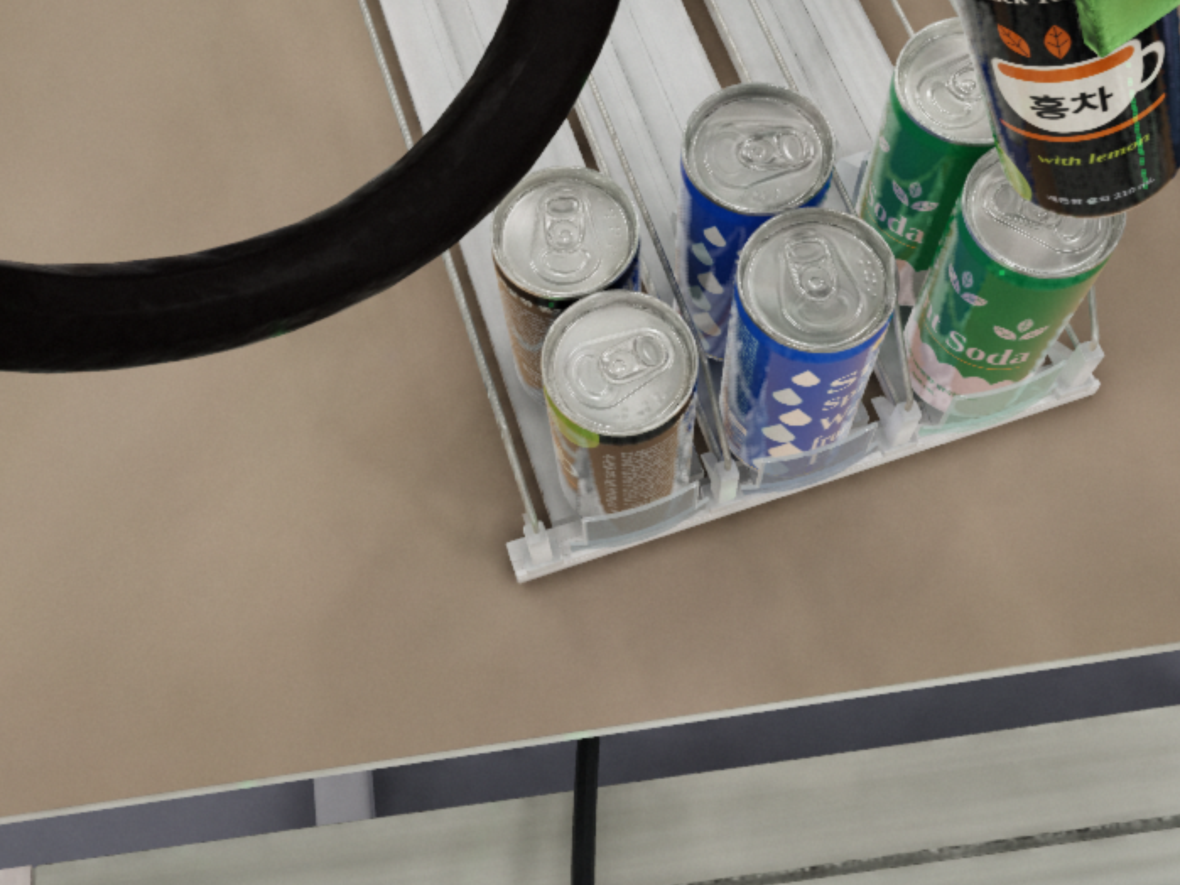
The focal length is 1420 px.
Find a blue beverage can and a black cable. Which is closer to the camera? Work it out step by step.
Blue beverage can: at (814, 272), depth ≈ 46.5 cm
Black cable: at (588, 850), depth ≈ 61.8 cm
Depths: 46.5 < 61.8
Closer to the camera: blue beverage can
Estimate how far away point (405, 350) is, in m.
0.619
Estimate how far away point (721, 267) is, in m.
0.512
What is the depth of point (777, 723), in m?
1.395
